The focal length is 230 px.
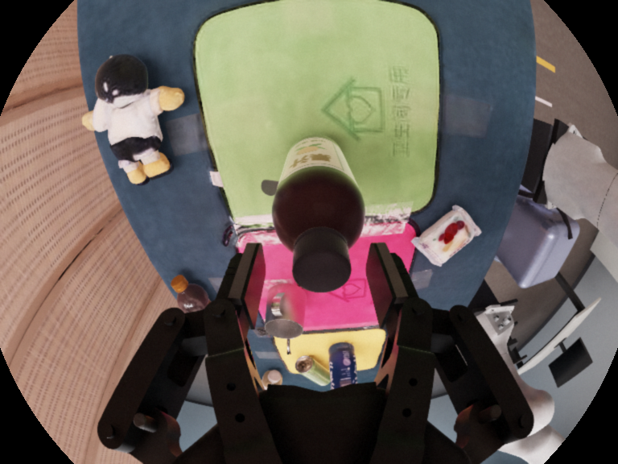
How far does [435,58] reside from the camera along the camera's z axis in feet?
0.607

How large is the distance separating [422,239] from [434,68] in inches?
9.59

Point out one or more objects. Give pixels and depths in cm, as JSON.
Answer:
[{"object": "blue drink bottle", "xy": [339, 360], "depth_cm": 47.5}, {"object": "steel pitcher", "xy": [283, 296], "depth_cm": 36.7}, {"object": "green drink can", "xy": [313, 371], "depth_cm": 53.3}, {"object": "dark juice bottle", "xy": [325, 169], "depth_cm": 14.2}]

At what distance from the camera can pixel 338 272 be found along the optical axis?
0.363ft

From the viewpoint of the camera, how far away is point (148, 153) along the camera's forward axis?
211 millimetres

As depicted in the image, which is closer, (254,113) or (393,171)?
(254,113)

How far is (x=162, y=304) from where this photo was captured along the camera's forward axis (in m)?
1.036

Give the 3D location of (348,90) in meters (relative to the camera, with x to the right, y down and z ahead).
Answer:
(0.045, -0.159, 0.219)

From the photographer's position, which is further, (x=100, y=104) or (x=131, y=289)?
(x=131, y=289)

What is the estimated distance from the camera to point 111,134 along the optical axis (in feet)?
0.645

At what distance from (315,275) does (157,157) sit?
25.1cm

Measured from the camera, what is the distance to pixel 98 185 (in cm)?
54.0

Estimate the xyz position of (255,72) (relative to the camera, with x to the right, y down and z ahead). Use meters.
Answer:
(-0.060, -0.178, 0.207)

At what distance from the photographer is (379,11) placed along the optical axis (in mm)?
159

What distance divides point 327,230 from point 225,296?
0.060 meters

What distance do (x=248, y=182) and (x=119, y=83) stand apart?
210 mm

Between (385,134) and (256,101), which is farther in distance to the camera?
(385,134)

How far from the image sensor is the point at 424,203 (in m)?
0.300
